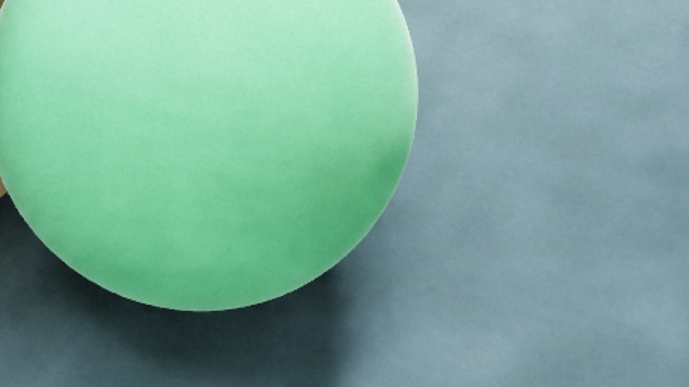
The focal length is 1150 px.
Which is farther from the spot the photo was taken from, the green ball at (223, 177) or pixel (650, 144)?
Answer:
Pixel (650, 144).
Which is farther from the spot the photo was taken from, pixel (489, 15) or pixel (523, 254)?
Answer:
Pixel (489, 15).
Which is farther from the spot the photo was taken from, pixel (130, 368) or pixel (583, 160)?
Answer:
Pixel (583, 160).
